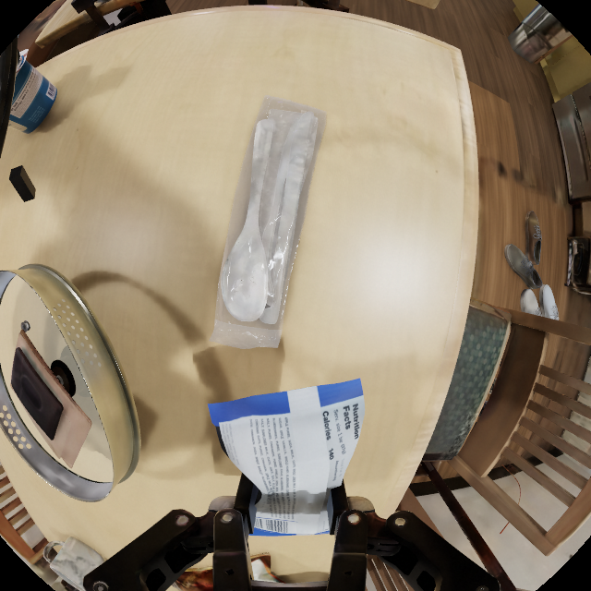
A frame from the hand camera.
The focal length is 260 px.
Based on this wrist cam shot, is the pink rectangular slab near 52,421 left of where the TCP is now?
Yes.
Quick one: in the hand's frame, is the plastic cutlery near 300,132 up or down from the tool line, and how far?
Up by 21.5 centimeters.
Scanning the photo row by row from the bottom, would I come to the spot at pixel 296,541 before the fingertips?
Yes.
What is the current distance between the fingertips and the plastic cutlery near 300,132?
22.3 centimeters.
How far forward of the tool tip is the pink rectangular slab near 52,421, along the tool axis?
1.0 centimeters.
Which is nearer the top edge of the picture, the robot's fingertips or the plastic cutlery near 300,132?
The plastic cutlery near 300,132.
